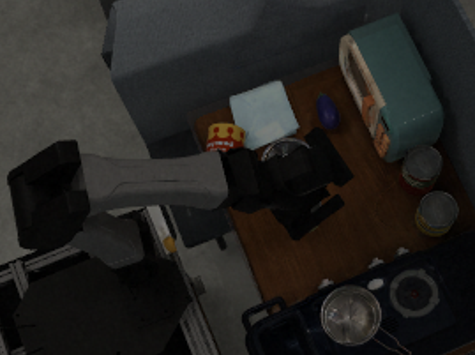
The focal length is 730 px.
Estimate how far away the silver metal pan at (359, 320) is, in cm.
119.7
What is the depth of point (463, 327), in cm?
122.2
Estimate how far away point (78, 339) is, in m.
1.216
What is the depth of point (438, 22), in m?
1.162
